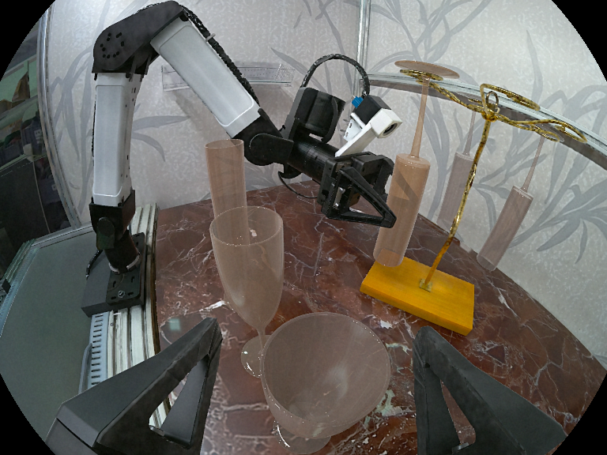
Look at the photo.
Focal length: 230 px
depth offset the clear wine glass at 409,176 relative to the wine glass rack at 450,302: -4.2 in
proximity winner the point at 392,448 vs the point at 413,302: the point at 392,448
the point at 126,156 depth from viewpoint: 10.3 in
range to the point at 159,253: 17.0 in
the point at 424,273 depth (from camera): 15.4 in
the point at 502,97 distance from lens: 12.7 in
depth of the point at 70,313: 10.4 in
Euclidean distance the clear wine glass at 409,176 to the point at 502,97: 16.4 in
